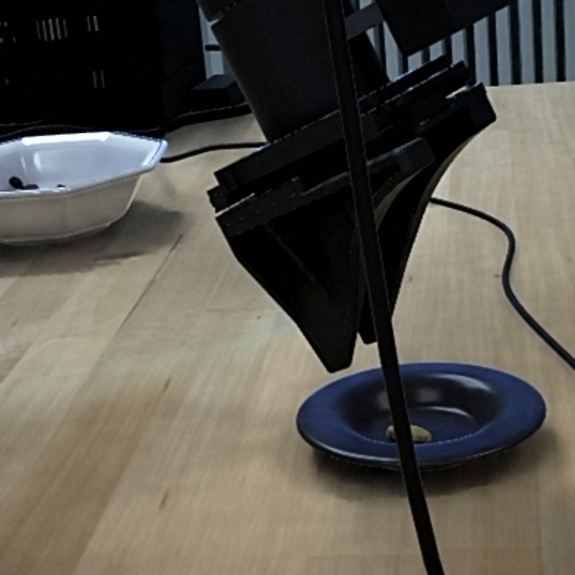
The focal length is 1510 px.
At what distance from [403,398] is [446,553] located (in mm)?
231

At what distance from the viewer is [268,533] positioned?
59.8 cm

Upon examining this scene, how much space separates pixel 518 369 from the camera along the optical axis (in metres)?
0.737

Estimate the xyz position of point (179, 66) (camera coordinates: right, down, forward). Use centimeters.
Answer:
(-9.7, -19.7, 135.2)

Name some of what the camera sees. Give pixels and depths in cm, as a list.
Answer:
- white bowl (109, 173): 110.0 cm

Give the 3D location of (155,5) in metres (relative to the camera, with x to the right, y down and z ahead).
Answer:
(-0.112, -0.240, 1.291)

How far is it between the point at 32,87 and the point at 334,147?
2.499 feet

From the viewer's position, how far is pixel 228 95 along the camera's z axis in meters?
1.374

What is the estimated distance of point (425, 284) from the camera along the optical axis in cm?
87.4

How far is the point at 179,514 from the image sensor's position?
621mm

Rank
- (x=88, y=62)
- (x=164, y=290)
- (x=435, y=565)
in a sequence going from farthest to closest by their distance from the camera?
1. (x=88, y=62)
2. (x=164, y=290)
3. (x=435, y=565)

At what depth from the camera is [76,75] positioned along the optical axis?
1.311 m

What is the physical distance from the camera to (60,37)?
4.274 feet

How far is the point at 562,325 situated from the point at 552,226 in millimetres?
184

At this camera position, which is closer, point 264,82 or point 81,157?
point 264,82

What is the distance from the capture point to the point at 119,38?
1.292m

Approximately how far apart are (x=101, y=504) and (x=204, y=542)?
6.2 centimetres

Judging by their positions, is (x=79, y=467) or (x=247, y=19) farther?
(x=79, y=467)
